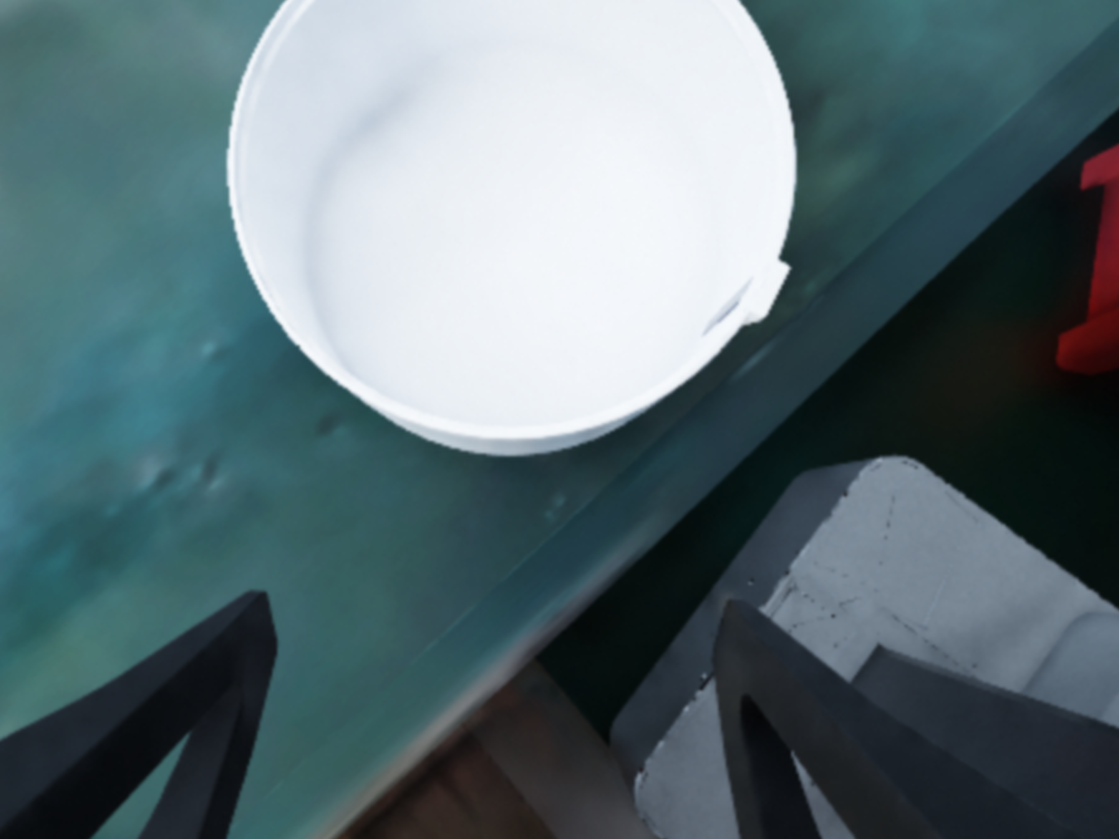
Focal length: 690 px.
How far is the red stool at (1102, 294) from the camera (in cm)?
103.7
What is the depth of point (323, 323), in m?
0.271
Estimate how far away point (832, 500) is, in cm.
77.7
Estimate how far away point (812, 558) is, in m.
0.755
